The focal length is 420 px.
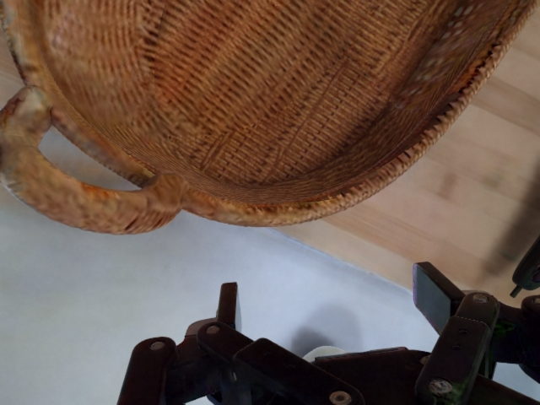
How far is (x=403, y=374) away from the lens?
0.392 ft

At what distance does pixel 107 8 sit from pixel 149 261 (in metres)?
0.178

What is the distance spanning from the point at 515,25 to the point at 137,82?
0.749 feet

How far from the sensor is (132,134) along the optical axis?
268 millimetres

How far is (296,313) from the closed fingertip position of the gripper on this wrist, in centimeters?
13.0

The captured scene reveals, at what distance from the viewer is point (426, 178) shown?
30.5cm

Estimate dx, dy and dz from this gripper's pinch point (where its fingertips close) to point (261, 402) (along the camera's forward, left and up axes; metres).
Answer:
(-0.077, 0.029, -0.023)

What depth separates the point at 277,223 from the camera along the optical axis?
0.762ft

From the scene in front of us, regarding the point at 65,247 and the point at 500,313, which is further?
the point at 65,247

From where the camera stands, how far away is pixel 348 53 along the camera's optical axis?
11.31 inches

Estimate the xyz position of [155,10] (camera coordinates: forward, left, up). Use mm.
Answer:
(281, 77, 129)

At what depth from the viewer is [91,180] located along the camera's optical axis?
1.034ft

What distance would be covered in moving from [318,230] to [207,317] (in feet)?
0.364

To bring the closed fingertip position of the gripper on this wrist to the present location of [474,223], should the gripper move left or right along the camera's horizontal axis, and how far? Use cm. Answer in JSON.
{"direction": "right", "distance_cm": 12.5}

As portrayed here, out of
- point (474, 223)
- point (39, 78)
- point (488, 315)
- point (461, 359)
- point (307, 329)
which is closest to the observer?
point (461, 359)

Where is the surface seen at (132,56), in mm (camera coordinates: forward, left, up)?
(278, 91, 97)

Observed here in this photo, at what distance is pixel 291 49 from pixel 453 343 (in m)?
0.223

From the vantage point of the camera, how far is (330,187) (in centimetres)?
27.5

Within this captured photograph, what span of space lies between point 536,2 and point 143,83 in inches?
9.37

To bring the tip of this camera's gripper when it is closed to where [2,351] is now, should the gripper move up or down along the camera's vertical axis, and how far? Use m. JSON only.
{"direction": "down", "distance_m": 0.075}

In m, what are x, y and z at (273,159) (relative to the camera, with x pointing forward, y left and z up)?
(0.291, -0.003, 0.030)

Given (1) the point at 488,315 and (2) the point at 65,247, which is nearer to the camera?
(1) the point at 488,315

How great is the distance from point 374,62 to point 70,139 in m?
0.201

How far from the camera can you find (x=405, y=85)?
291mm

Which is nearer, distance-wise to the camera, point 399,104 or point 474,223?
point 399,104

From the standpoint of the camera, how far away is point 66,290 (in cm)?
32.0

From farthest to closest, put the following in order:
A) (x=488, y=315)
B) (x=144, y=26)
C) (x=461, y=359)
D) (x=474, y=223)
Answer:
(x=474, y=223), (x=144, y=26), (x=488, y=315), (x=461, y=359)
